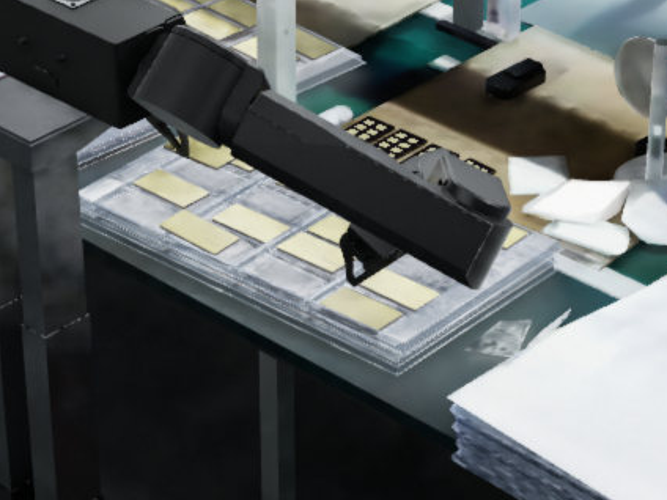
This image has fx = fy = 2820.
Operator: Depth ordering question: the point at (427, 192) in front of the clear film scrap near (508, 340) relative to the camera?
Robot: yes
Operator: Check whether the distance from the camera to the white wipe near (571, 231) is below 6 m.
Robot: yes
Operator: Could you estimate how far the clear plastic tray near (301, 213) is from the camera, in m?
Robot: about 3.99 m
